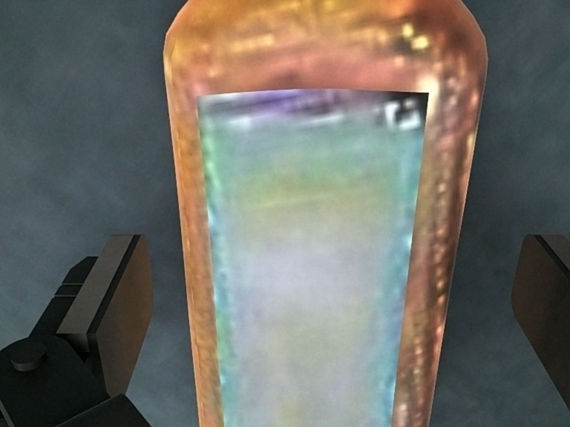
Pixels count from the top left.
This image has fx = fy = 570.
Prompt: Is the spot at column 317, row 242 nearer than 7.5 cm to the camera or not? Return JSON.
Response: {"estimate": false}

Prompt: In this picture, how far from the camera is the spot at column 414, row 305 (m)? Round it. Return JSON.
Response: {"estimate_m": 0.12}

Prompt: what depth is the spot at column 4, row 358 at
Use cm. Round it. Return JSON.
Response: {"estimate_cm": 9}

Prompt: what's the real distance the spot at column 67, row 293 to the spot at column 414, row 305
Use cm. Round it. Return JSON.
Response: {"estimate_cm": 7}

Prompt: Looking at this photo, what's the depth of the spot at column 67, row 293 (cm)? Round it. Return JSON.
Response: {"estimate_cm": 11}

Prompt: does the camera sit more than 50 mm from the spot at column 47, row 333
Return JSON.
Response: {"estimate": true}

